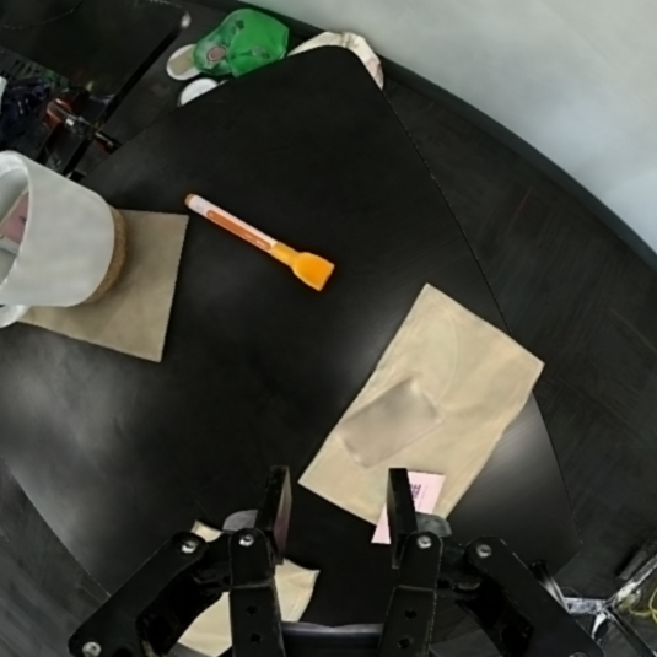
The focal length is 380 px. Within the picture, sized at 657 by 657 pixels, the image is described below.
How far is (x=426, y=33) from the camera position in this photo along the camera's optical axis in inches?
33.93

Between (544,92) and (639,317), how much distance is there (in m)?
0.944

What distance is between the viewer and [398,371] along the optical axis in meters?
0.249

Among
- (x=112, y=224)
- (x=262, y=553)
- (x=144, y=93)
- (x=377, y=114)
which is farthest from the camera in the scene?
(x=144, y=93)

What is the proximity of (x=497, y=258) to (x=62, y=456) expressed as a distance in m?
1.275

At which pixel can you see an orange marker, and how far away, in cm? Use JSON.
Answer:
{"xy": [235, 226], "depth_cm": 24.7}

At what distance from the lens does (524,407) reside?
0.810 ft

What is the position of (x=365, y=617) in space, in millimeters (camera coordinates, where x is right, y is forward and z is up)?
(27, 258, -243)

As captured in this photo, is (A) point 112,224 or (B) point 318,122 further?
(B) point 318,122

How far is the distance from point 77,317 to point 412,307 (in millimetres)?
252

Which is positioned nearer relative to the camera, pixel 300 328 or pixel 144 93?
pixel 300 328

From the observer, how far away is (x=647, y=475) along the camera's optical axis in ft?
3.820

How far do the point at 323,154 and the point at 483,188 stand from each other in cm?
113.7

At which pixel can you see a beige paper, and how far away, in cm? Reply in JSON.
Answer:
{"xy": [421, 410], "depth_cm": 25.0}

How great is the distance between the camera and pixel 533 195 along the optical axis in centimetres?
117.4

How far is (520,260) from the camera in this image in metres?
1.187

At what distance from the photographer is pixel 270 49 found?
3.603 ft

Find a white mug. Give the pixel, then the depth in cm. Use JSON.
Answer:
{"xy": [57, 247], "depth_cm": 17.4}

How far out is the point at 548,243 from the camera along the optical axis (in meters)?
1.176

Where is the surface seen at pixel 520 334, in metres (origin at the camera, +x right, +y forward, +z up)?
(0.652, 1.196, -0.026)
